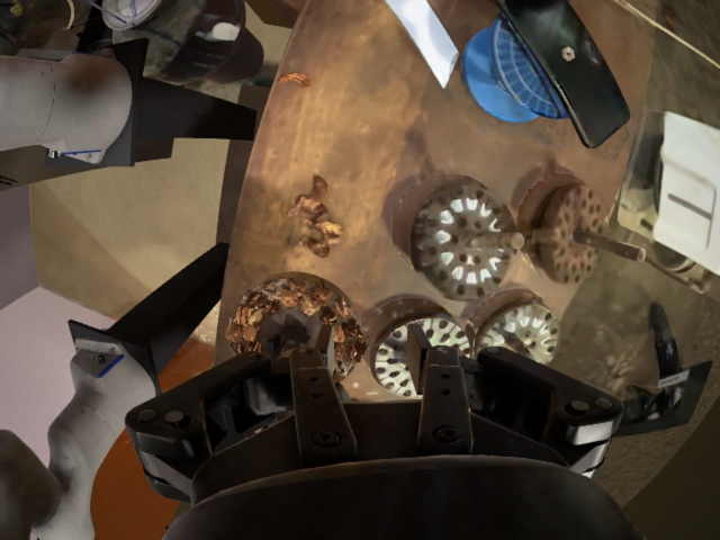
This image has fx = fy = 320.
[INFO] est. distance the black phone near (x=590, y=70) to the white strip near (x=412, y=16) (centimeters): 22.3
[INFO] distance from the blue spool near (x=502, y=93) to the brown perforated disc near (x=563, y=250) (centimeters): 22.6
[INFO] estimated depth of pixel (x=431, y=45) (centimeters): 32.6
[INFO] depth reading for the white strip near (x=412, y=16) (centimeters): 31.2
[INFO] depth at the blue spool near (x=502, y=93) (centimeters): 33.3
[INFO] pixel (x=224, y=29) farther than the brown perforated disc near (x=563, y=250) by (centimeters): 23.8
